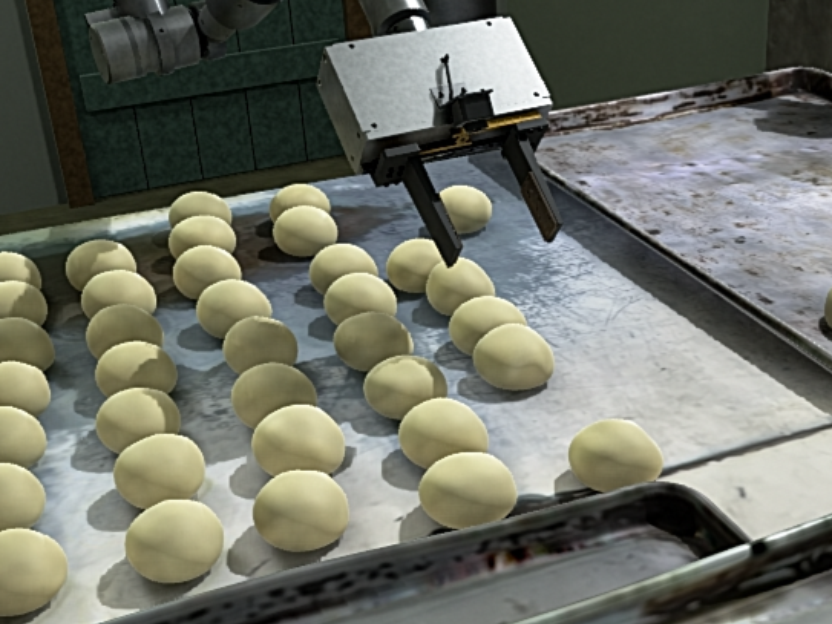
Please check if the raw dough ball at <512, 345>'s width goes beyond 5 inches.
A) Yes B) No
B
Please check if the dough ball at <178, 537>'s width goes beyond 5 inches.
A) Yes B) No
B
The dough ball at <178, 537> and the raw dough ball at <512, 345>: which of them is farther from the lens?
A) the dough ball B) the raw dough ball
B
